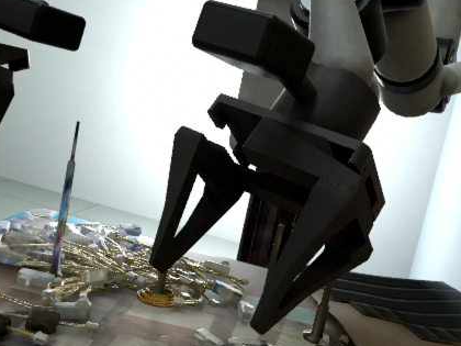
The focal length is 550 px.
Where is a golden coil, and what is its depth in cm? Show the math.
Pixel: (159, 298)
Opposite edges: (136, 294), (173, 299)
Size in pixels = √((173 − 136)² + (299 − 294)²) = 37 px
Physical size ≈ 3.0 cm
Depth = focal length × physical size / size in pixels = 550 × 3.0 / 37 = 44.6 cm
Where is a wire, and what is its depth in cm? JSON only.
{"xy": [49, 325], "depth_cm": 36.1}
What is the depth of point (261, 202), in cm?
102.2
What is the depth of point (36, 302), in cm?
40.9
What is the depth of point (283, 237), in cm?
100.6
